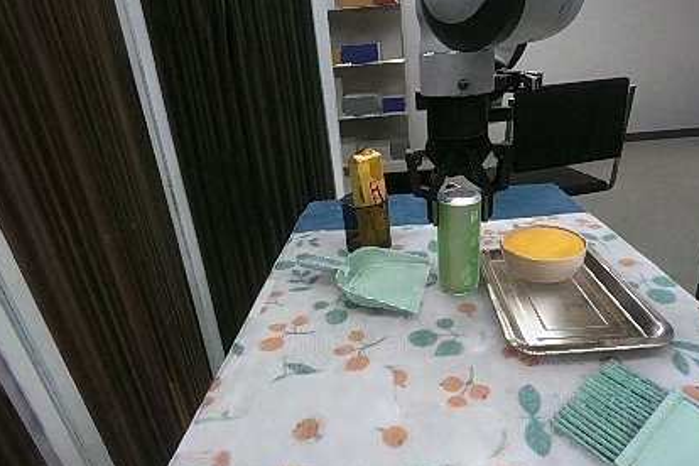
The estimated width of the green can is 56 millimetres.
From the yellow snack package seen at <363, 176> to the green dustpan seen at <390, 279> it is 171 millimetres.
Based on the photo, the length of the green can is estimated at 148 millimetres.
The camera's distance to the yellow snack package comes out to 671 millimetres.
